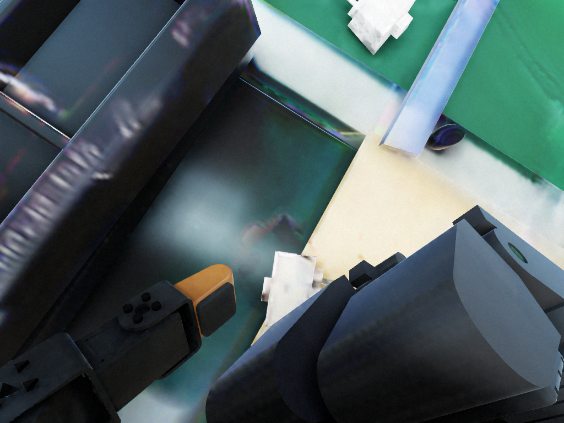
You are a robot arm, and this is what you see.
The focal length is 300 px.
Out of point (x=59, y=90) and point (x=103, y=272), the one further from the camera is point (x=103, y=272).
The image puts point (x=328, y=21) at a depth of 25.9cm.
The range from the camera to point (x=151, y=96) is 16.4cm.
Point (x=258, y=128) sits 24.1cm from the camera.
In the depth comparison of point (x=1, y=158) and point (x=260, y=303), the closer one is point (x=1, y=158).
